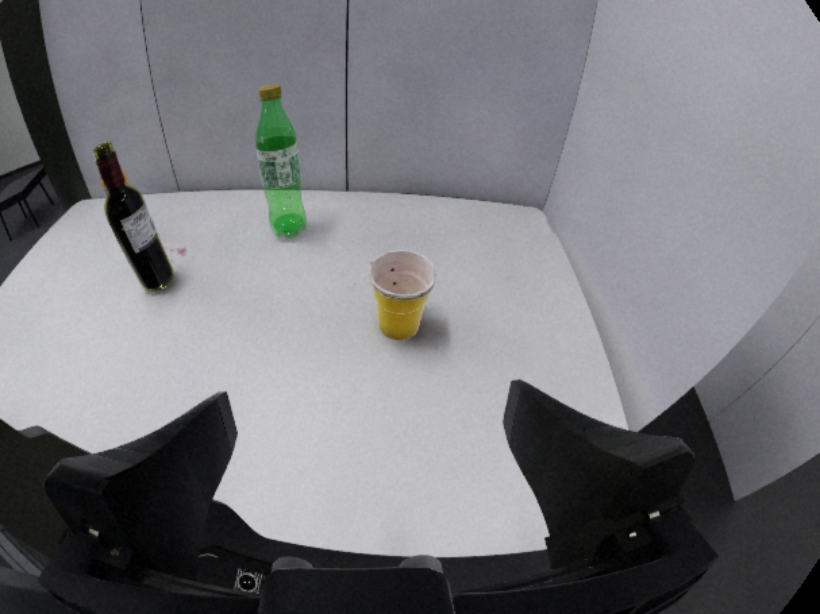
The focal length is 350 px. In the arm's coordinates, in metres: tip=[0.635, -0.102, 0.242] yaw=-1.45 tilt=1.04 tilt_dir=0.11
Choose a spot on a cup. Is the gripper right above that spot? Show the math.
Cup: pixel (404, 274)
Where the gripper would land: (373, 509)
Offset right in the image ≈ 0.044 m
Offset up in the image ≈ 0.249 m
Image right, in the arm's axes = (cos(yaw), sin(yaw)) = (cos(-1.45), sin(-1.45)) = (0.121, -0.993)
Image up, in the arm's axes = (-sin(yaw), cos(yaw)) = (0.993, 0.121)
Move = offset right * image right + offset up * image up = 0.044 * (0.121, -0.993) + 0.249 * (0.993, 0.121) = (0.253, -0.014) m
Target = tip + move = (0.635, -0.102) + (0.253, -0.014) = (0.888, -0.116) m
Length of the move = sqrt(0.253^2 + (-0.014)^2) = 0.253 m
Lined up (within 0.02 m)? 0.253 >= 0.02, so no
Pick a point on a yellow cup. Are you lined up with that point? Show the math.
Yellow cup: pixel (403, 313)
Where the gripper would land: (373, 509)
Offset right in the image ≈ 0.039 m
Offset up in the image ≈ 0.193 m
Image right, in the arm's axes = (cos(yaw), sin(yaw)) = (cos(-1.45), sin(-1.45)) = (0.121, -0.993)
Image up, in the arm's axes = (-sin(yaw), cos(yaw)) = (0.993, 0.121)
Move = offset right * image right + offset up * image up = 0.039 * (0.121, -0.993) + 0.193 * (0.993, 0.121) = (0.196, -0.015) m
Target = tip + move = (0.635, -0.102) + (0.196, -0.015) = (0.831, -0.117) m
Length of the move = sqrt(0.196^2 + (-0.015)^2) = 0.197 m
Lined up (within 0.02 m)? 0.197 >= 0.02, so no
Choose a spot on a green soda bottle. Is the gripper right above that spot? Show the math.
Green soda bottle: pixel (270, 138)
Where the gripper would land: (373, 509)
Offset right in the image ≈ -0.131 m
Offset up in the image ≈ 0.401 m
Image right, in the arm's axes = (cos(yaw), sin(yaw)) = (cos(-1.45), sin(-1.45)) = (0.121, -0.993)
Image up, in the arm's axes = (-sin(yaw), cos(yaw)) = (0.993, 0.121)
Move = offset right * image right + offset up * image up = -0.131 * (0.121, -0.993) + 0.401 * (0.993, 0.121) = (0.382, 0.179) m
Target = tip + move = (0.635, -0.102) + (0.382, 0.179) = (1.017, 0.077) m
Length of the move = sqrt(0.382^2 + 0.179^2) = 0.422 m
Lined up (within 0.02 m)? 0.422 >= 0.02, so no
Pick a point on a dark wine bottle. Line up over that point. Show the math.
Dark wine bottle: pixel (119, 201)
Where the gripper would land: (373, 509)
Offset right in the image ≈ -0.325 m
Offset up in the image ≈ 0.293 m
Image right, in the arm's axes = (cos(yaw), sin(yaw)) = (cos(-1.45), sin(-1.45)) = (0.121, -0.993)
Image up, in the arm's axes = (-sin(yaw), cos(yaw)) = (0.993, 0.121)
Move = offset right * image right + offset up * image up = -0.325 * (0.121, -0.993) + 0.293 * (0.993, 0.121) = (0.252, 0.358) m
Target = tip + move = (0.635, -0.102) + (0.252, 0.358) = (0.887, 0.256) m
Length of the move = sqrt(0.252^2 + 0.358^2) = 0.438 m
Lined up before the move (within 0.02 m)? 0.438 >= 0.02, so no
